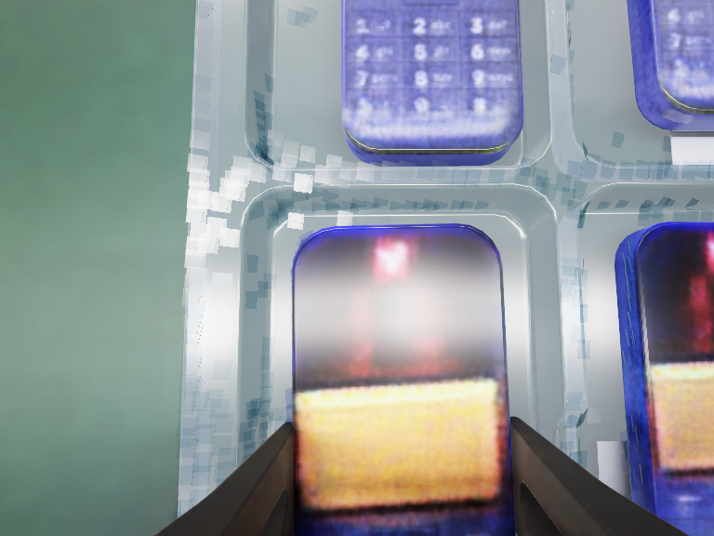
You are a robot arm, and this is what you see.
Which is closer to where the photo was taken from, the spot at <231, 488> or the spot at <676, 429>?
the spot at <231, 488>

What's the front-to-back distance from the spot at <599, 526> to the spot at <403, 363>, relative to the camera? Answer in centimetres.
approx. 4.1 centimeters

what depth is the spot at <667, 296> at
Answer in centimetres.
approx. 10.8 centimeters

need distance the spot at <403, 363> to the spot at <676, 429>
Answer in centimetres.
approx. 7.5 centimeters

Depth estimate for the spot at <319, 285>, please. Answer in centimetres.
approx. 10.3 centimeters

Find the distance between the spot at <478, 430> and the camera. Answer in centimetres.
approx. 9.7 centimeters

